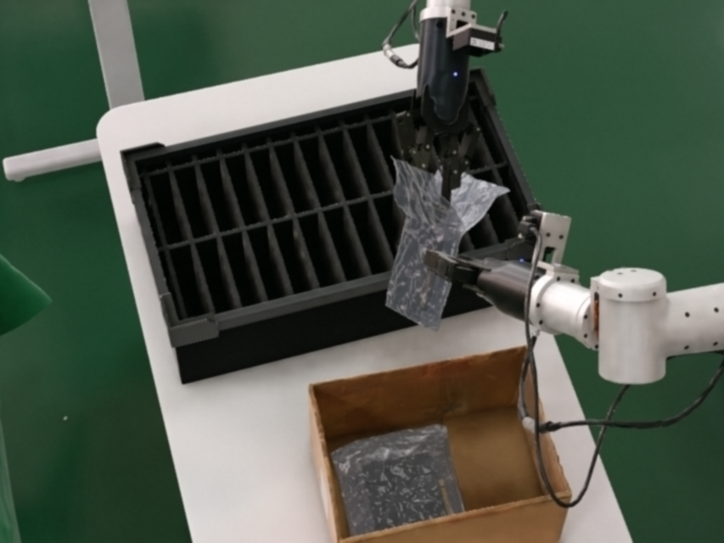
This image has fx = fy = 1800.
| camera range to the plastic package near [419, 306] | 235 cm |
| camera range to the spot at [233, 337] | 256 cm |
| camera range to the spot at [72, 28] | 400 cm |
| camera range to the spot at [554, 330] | 213 cm |
